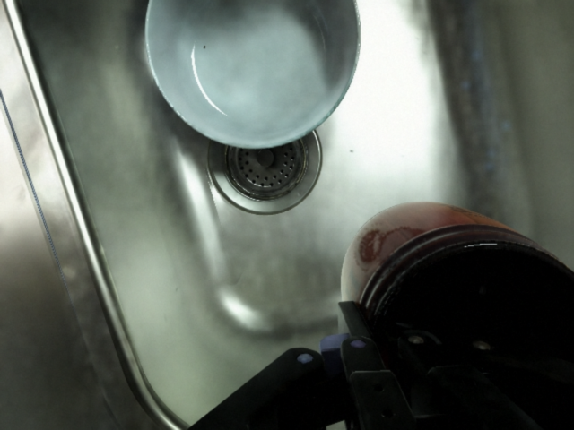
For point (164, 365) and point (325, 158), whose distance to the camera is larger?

point (325, 158)

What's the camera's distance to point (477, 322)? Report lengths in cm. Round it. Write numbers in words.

twenty-two centimetres

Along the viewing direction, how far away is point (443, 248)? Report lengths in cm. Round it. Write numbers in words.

thirteen centimetres

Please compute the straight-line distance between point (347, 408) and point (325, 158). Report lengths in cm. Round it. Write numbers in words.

twenty-nine centimetres

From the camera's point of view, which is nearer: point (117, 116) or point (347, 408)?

point (347, 408)

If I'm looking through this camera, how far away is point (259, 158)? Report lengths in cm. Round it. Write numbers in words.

thirty-nine centimetres

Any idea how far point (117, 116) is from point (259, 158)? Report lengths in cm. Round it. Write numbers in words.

fourteen centimetres

